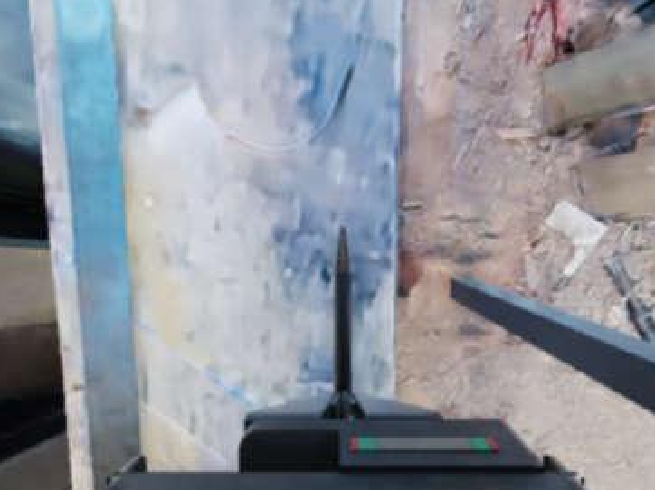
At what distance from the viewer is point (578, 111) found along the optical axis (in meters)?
0.788

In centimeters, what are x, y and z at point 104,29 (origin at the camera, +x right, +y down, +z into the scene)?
(-10.7, -10.2, 20.1)

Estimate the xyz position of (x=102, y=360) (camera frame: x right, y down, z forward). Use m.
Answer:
(-0.119, 0.063, 0.207)

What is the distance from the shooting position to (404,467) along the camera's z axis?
0.078m

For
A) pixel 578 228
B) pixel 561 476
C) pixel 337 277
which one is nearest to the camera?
pixel 561 476

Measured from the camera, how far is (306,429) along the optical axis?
94 millimetres

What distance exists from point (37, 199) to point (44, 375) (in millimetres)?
249

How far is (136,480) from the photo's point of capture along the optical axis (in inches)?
3.07

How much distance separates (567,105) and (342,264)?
0.844 metres

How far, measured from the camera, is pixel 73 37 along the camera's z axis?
20.1cm

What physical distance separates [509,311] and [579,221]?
0.429m

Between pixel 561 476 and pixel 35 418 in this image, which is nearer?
pixel 561 476

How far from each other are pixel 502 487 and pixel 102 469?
22.2 centimetres

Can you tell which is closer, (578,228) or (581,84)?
(581,84)

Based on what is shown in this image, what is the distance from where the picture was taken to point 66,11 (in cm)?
20.0

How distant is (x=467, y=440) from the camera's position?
86 mm

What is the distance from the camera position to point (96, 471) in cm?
21.0
